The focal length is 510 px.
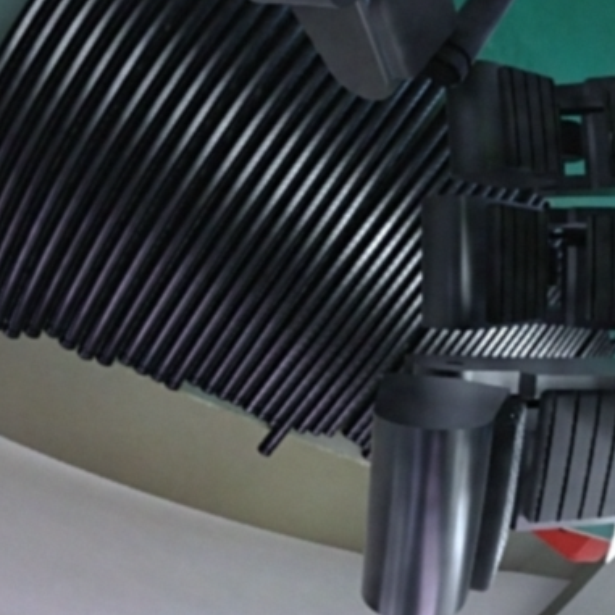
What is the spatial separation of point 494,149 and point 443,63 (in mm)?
19

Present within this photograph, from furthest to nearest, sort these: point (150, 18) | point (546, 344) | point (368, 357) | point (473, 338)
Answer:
point (546, 344) > point (473, 338) > point (368, 357) > point (150, 18)

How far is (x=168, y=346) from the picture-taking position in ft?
0.67

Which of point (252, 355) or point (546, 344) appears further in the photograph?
point (546, 344)

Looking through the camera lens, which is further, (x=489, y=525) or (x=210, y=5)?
(x=210, y=5)

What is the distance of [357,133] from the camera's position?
19.9 cm

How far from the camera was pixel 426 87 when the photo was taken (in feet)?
0.67

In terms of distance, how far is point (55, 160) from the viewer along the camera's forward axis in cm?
15.8

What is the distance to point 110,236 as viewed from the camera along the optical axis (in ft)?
0.58

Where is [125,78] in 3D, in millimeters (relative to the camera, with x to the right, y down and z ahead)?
(-63, -80, 156)

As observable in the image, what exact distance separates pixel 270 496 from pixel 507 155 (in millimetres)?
1289

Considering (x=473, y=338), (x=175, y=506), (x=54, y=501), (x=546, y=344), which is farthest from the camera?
(x=175, y=506)

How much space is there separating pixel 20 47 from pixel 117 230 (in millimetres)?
77

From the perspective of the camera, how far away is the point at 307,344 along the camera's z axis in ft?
0.76

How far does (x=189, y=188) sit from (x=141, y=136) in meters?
0.03

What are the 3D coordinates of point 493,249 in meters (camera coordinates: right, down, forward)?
(0.031, -0.010, 0.081)

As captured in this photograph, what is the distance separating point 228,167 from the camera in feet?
0.60

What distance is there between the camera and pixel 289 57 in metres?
0.18

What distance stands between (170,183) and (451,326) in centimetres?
13.8

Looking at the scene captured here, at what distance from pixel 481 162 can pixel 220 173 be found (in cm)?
11.7

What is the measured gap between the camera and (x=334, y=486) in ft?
4.40

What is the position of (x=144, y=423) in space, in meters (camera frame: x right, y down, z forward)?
(-0.348, 0.245, 1.025)

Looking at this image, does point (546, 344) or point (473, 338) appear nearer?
point (473, 338)
